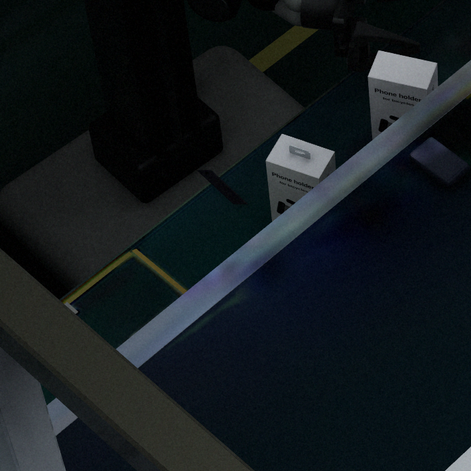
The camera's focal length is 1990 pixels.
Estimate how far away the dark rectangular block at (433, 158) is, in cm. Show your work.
Actual span ≈ 5.4 cm
Edges: (418, 146), (460, 178)
Span in pixels = √((460 − 418)² + (178 − 146)²) = 53 px
Distance = focal length × actual span ÷ span in pixels = 1990 × 5.4 ÷ 53 = 202.8 cm
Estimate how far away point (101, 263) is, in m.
2.93
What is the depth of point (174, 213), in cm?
236.6
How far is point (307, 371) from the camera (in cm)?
181.6
